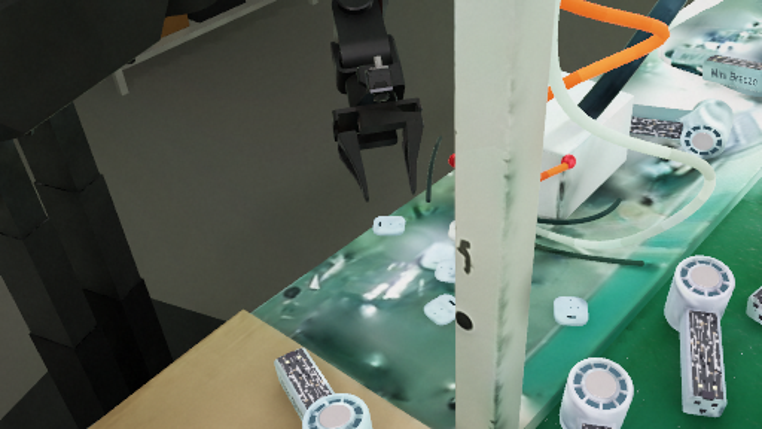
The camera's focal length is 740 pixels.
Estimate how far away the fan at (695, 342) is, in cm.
70.7
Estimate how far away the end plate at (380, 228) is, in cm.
83.5
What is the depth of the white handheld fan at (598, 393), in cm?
57.9
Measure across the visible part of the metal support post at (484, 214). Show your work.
True size ≈ 5.2 cm
Edge pixels: (455, 214), (537, 214)
Size in pixels = 537 − 455 = 82 px
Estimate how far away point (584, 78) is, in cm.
46.2
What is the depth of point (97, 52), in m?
0.732
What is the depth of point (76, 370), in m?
1.002
